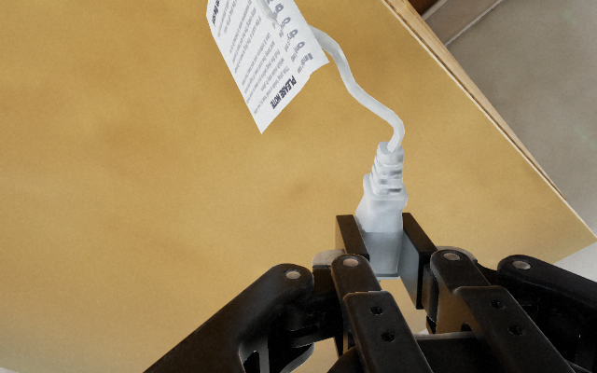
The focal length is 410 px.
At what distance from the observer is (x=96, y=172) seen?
26.1 cm

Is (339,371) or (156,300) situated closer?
(339,371)

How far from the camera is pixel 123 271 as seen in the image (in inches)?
12.69

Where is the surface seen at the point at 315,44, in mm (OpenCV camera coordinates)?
(5, -39, 111)

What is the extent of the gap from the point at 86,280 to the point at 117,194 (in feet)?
0.333

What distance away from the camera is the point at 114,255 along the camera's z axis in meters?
0.311

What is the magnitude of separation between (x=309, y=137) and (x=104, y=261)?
7.51 inches

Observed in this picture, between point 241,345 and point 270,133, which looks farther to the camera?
point 270,133

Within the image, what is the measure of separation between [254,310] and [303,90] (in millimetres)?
152

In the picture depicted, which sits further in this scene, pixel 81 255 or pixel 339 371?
pixel 81 255

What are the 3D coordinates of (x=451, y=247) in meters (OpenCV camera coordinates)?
(0.052, 0.021, 0.140)

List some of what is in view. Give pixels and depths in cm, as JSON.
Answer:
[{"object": "white cord label", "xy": [272, 64], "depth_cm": 13.4}]

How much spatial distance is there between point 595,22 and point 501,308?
655mm

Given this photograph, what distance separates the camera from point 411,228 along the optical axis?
150 mm

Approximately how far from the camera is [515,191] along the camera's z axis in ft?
0.899

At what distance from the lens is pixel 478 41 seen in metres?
0.750

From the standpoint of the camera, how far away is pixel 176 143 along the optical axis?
0.814ft

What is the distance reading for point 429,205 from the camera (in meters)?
0.281
